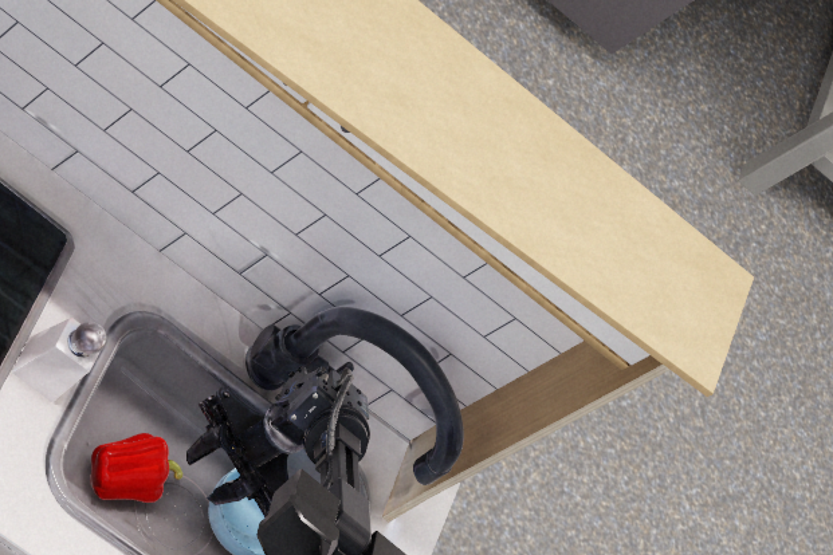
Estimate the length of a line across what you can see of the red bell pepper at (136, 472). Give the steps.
Real span ~ 5.1 cm
Endpoints: (136, 434), (136, 500)
Span in the image = 500 - 434 = 66 px
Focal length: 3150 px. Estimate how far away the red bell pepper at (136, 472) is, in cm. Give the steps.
Depth = focal length * real span / span in the image = 3150 * 5.1 / 66 = 243.4 cm
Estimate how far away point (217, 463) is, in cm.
251.8
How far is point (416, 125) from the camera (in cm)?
213.1
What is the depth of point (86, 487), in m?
2.433
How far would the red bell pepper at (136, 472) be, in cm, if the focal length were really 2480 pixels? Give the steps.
Depth = focal length * real span / span in the image = 2480 * 5.1 / 66 = 191.6 cm
